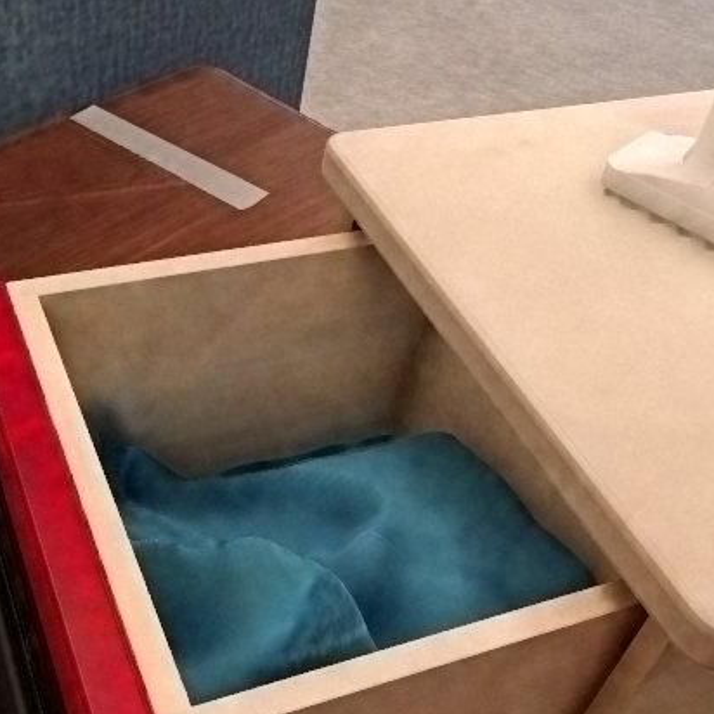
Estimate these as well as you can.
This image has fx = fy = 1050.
Q: Please determine how far apart point 697,612 and the white utensil at 695,179 are. Report lengths in mm.
A: About 110 mm apart.
Q: How much distance separates the camera from the white utensil at 695,179? Report lengths in mm.
A: The camera is 239 mm from the white utensil at 695,179.
Q: What's the front-to-back distance from point 697,612 to point 250,510, relative to the camera? Report lengths in mm.
A: 86 mm more distance.
